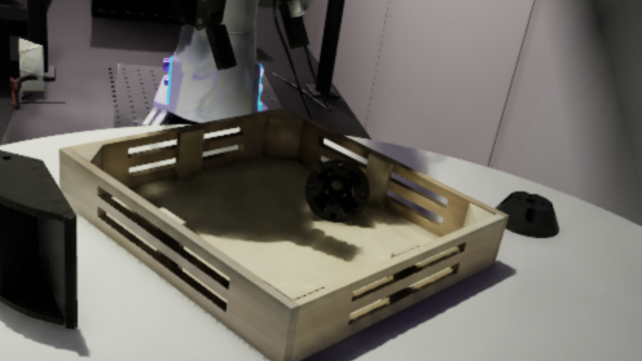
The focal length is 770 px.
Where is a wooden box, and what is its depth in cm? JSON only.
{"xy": [302, 298], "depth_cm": 52.8}
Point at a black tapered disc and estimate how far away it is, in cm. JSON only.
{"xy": [533, 218], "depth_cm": 79.9}
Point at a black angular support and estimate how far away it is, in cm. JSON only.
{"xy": [47, 267], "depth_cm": 56.8}
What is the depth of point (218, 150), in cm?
86.2
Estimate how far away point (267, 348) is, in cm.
54.5
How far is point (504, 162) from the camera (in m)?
2.238
